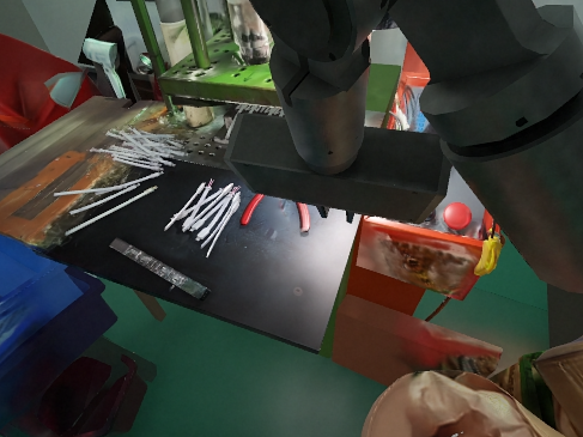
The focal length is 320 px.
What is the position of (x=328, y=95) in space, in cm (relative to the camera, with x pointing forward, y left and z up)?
(14.6, -1.6, 5.5)

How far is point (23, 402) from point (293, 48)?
959 millimetres

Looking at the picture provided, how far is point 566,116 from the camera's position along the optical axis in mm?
142

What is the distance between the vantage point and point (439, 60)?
6.29 inches

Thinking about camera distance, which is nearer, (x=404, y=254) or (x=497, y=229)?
(x=497, y=229)

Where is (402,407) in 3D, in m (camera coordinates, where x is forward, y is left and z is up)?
(0.773, -0.255, -0.438)

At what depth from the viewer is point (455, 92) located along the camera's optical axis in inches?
6.08

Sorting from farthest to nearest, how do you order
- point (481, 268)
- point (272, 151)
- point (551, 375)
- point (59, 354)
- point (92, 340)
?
1. point (92, 340)
2. point (59, 354)
3. point (551, 375)
4. point (481, 268)
5. point (272, 151)

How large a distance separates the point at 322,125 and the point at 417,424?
2.775ft

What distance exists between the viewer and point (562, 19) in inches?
5.27

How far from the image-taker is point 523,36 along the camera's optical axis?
129 millimetres

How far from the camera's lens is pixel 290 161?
0.247 metres

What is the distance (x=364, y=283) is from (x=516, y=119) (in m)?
0.754

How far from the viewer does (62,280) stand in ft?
2.096

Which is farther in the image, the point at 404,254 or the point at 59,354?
the point at 59,354

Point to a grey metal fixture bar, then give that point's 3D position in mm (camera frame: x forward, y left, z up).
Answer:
[120,243], at (465, 256, -37)

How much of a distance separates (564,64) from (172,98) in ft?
1.814

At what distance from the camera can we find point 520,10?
4.96 inches
